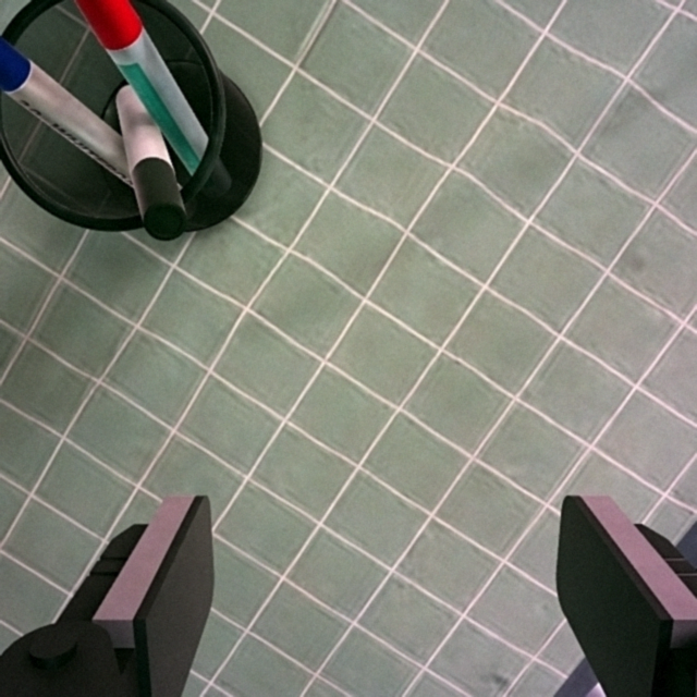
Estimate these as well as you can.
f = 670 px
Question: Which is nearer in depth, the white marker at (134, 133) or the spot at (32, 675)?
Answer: The spot at (32, 675), by the look of it.

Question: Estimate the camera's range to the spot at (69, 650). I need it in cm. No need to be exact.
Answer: It's roughly 7 cm from the lens.

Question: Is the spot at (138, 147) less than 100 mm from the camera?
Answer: no

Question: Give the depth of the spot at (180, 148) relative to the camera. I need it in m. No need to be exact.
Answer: 0.30 m.

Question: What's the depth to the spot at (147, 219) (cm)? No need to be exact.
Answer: Roughly 22 cm from the viewpoint.

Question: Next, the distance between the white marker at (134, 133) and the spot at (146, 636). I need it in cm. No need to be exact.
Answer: approx 23 cm

